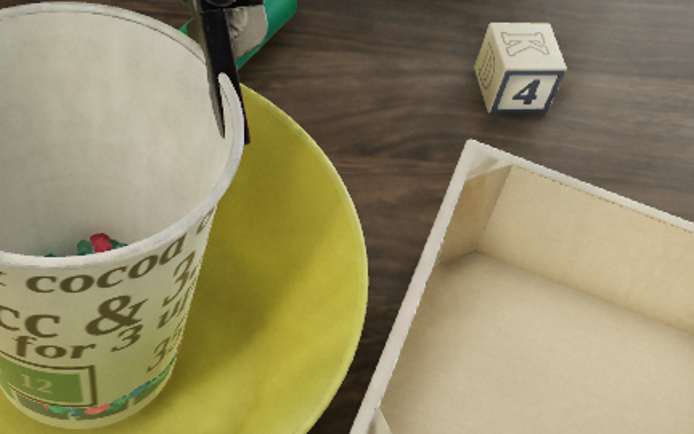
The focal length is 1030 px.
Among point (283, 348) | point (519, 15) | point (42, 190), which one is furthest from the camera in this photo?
point (519, 15)

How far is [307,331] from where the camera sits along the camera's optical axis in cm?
34.6

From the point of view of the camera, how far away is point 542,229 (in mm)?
388

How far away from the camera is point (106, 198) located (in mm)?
344

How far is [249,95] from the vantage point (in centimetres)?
36.3

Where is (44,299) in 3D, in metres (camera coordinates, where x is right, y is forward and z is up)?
(-0.074, 0.259, -0.020)

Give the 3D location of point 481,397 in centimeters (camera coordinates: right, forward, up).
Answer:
(4.9, 37.6, -6.6)

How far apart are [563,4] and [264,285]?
0.774 ft

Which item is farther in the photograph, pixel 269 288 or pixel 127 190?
pixel 269 288

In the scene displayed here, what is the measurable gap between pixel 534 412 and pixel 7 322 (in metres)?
0.192

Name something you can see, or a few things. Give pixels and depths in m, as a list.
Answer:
- paper cup [45, 156]: 0.327 m
- wooden box [625, 426]: 0.377 m
- cream wooden cube [510, 68]: 0.441 m

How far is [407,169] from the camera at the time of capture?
0.439 m

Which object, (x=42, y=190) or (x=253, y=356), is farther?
(x=253, y=356)

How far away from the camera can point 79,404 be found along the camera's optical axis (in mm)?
318

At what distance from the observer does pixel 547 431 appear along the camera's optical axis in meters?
0.372

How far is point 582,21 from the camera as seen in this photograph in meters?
0.510

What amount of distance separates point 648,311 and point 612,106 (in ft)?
0.382
